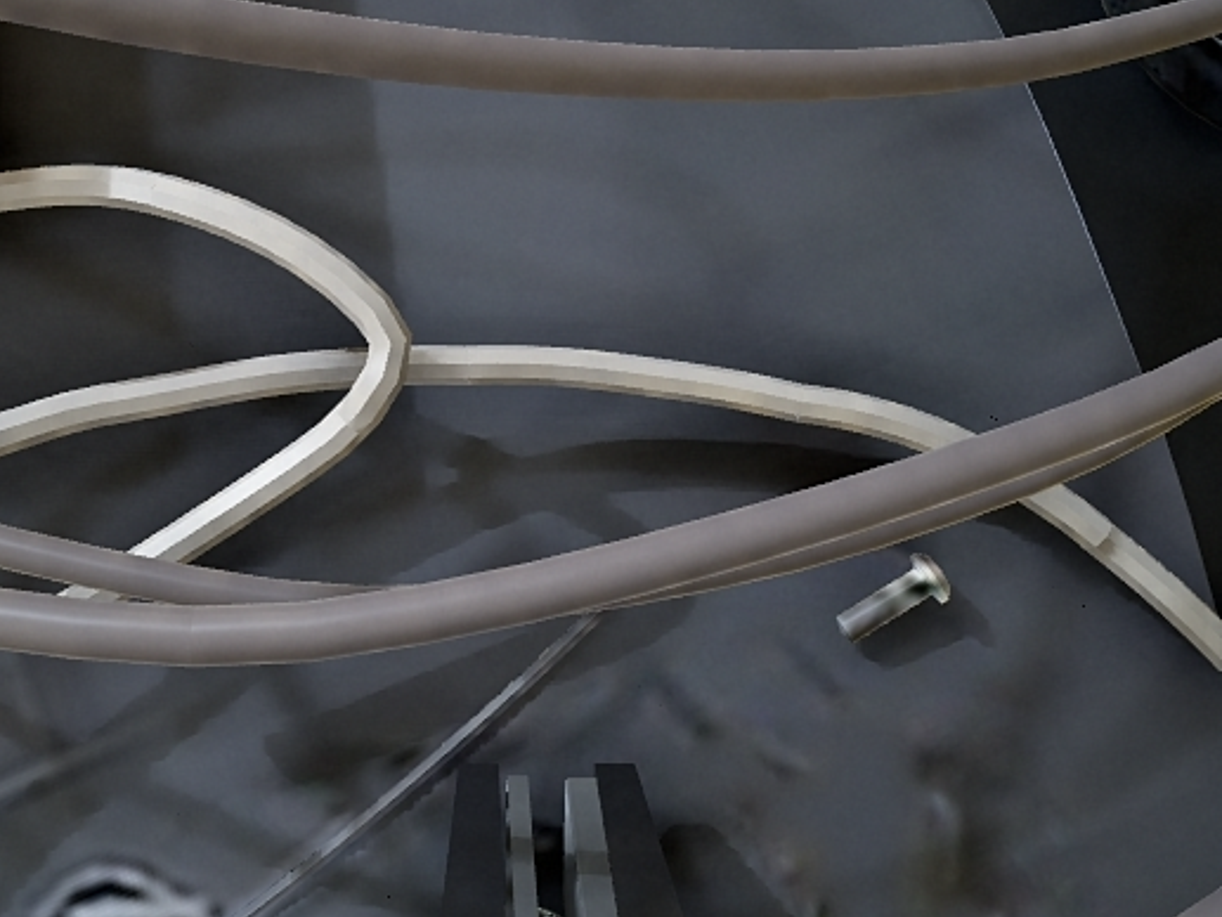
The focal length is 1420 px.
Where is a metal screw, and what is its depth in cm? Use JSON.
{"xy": [852, 622], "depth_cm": 14.8}
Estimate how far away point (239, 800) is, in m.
0.151
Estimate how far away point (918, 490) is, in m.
0.078
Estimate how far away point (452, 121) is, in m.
0.161
